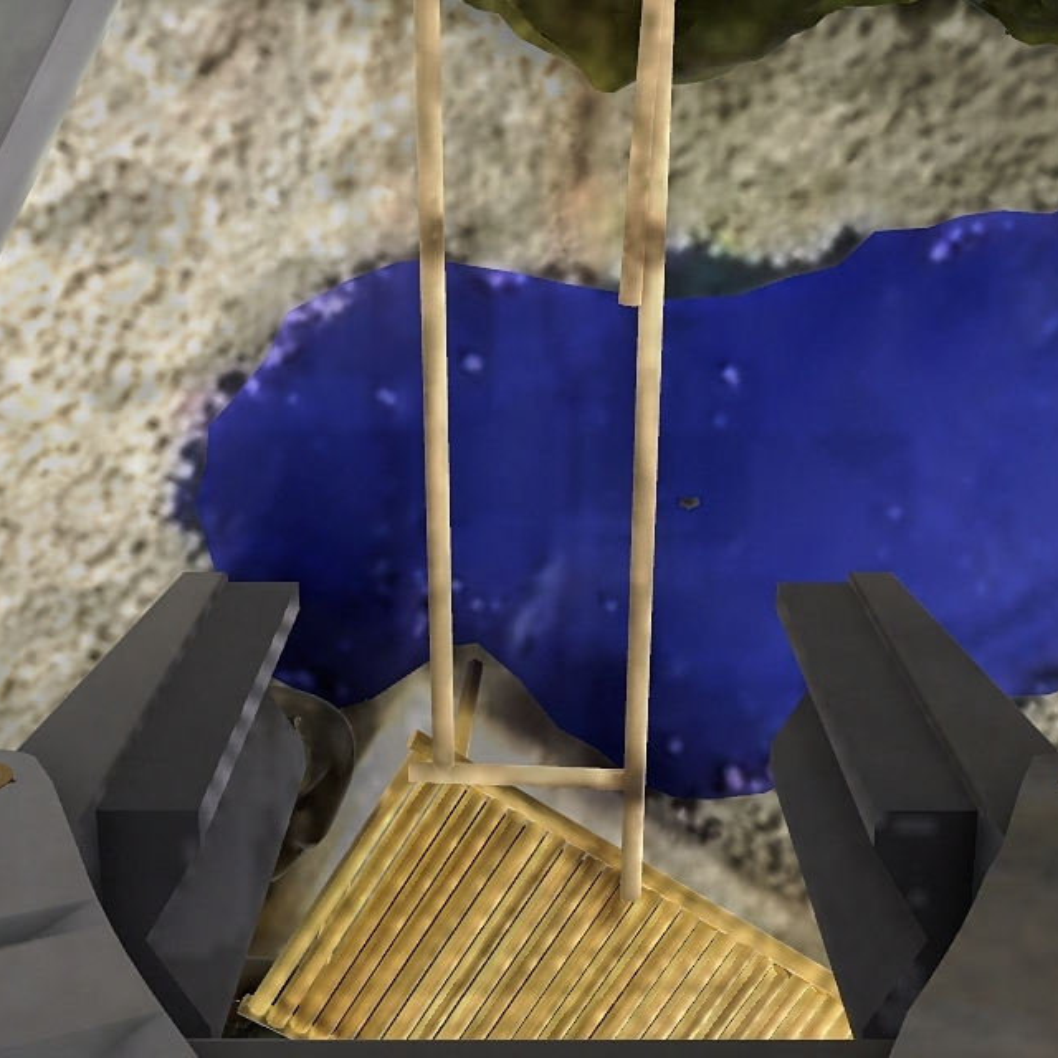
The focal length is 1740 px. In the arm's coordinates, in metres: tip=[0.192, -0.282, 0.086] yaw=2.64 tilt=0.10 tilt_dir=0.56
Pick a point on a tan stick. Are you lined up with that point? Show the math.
Tan stick: pixel (652, 243)
Going straight down, the gripper lands at: (567, 397)
Gap right in the picture ≈ 0.012 m
Gap up in the picture ≈ 0.037 m
Picture right, in the arm's axes = (cos(yaw), sin(yaw)) = (cos(2.64), sin(2.64)) = (-0.877, 0.481)
Picture up, in the arm's axes = (-sin(yaw), cos(yaw)) = (-0.481, -0.877)
Move = gap right × picture right + gap up × picture up = 0.012 × (-0.877, 0.481) + 0.037 × (-0.481, -0.877) = (-0.028, -0.027) m
Target = tip + move = (0.192, -0.282) + (-0.028, -0.027) = (0.164, -0.309) m
Length of the move = √((-0.028)² + (-0.027)²) = 0.039 m
Lined up (within 0.02 m)? 0.039 ≥ 0.02, so no
